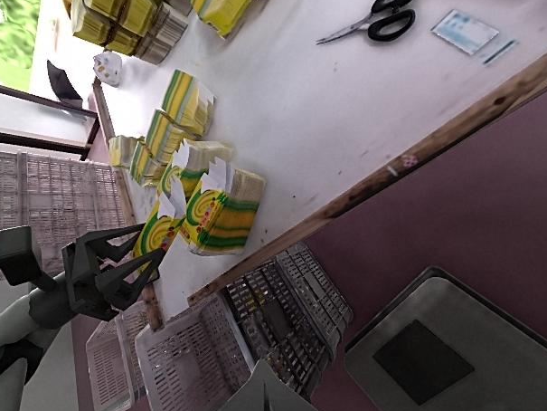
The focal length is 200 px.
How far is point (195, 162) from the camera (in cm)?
41.7
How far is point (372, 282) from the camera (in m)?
0.853
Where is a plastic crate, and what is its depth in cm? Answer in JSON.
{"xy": [278, 316], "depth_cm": 62.0}
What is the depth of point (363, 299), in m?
0.872
